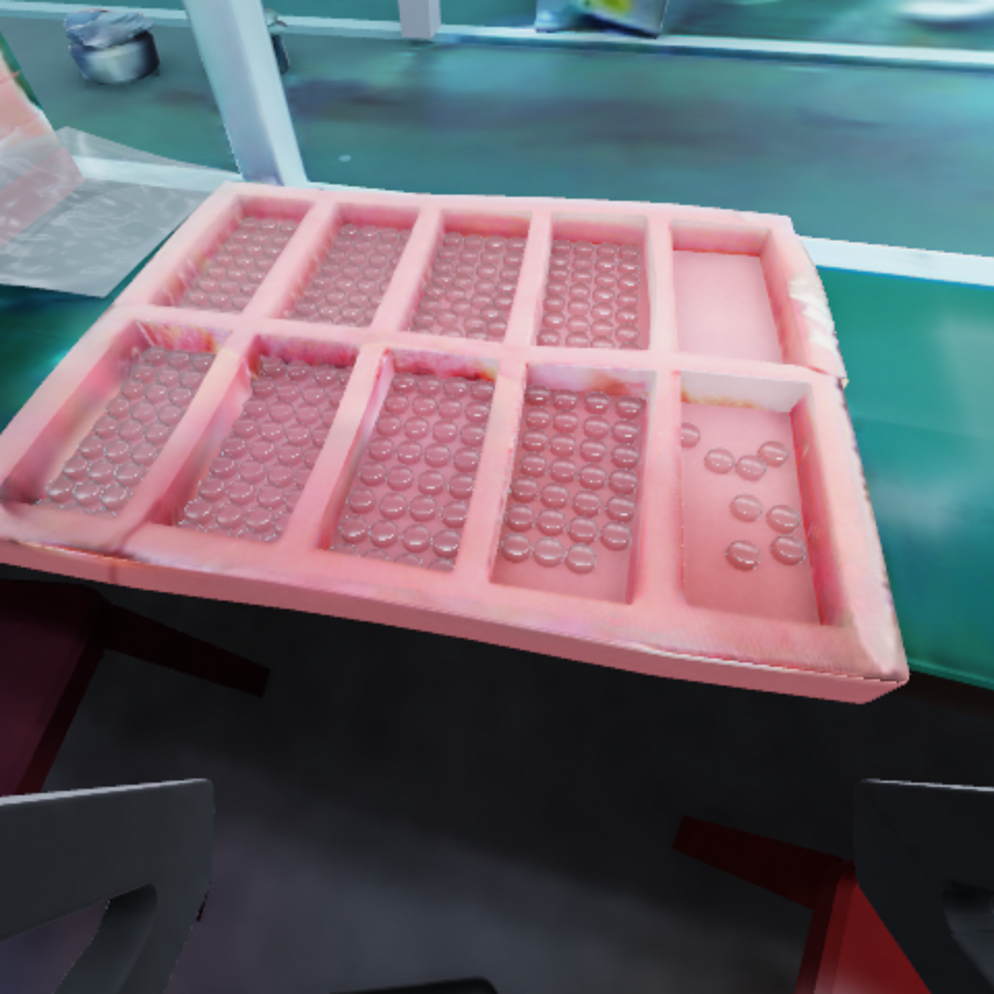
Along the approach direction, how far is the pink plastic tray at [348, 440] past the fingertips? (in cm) 20.3 cm
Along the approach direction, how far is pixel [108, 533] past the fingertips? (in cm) 17.1 cm
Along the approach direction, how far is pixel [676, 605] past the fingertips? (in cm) 14.6 cm
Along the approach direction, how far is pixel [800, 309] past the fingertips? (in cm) 23.8 cm
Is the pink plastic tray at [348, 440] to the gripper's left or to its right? left
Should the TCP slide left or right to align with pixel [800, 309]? right
